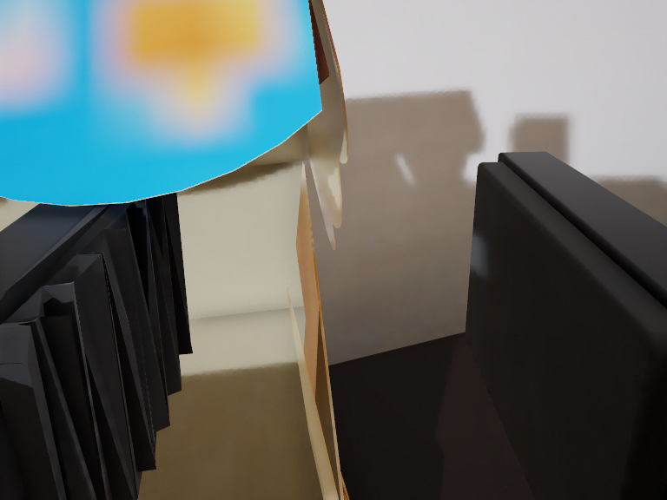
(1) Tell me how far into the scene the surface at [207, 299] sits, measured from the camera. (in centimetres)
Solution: About 22cm
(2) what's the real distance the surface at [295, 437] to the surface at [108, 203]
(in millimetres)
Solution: About 146mm
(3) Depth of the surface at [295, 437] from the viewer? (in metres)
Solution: About 0.19m
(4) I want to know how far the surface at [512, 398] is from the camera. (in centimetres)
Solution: About 7cm
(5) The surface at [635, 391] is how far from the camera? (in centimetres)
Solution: About 4cm
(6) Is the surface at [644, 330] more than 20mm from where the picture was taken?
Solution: Yes
